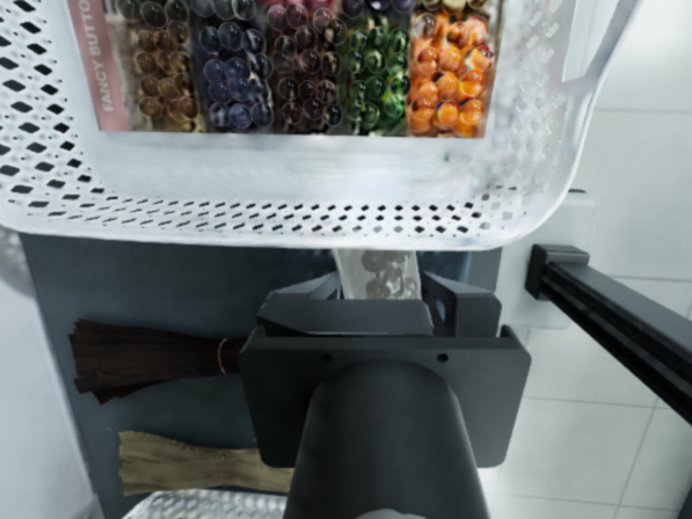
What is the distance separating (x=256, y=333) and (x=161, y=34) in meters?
0.204

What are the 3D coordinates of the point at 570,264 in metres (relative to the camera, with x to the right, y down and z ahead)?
(0.634, 0.011, 0.732)

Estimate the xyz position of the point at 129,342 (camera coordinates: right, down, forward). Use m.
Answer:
(-0.184, 0.069, 0.279)

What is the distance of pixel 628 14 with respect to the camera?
8.6 centimetres

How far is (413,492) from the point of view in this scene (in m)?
0.067

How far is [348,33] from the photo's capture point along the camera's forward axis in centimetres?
17.0

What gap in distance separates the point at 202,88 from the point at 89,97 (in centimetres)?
8.7

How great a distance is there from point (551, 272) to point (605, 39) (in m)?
0.793

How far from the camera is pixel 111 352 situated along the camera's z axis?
0.276 m

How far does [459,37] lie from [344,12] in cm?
7.1

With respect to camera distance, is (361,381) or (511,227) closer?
(361,381)

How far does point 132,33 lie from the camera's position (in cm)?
19.6

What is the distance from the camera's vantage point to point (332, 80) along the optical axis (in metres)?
0.181

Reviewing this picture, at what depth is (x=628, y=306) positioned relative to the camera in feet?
1.679

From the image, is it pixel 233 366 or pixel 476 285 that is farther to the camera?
pixel 476 285

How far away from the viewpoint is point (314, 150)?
200 millimetres

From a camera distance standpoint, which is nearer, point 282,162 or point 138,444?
point 282,162
